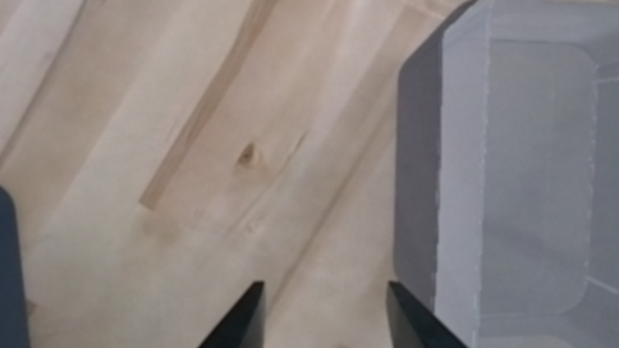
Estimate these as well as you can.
**What move in the plane at right angles to the fingers makes the tool tip face the grey basket located at (411,97) head-on? A rough figure will do.**
right by 6 cm, up by 5 cm

**From the fingertips, how far forward (along the gripper axis) is the grey basket located at (411,97)? A rough figure will do.**
11 cm

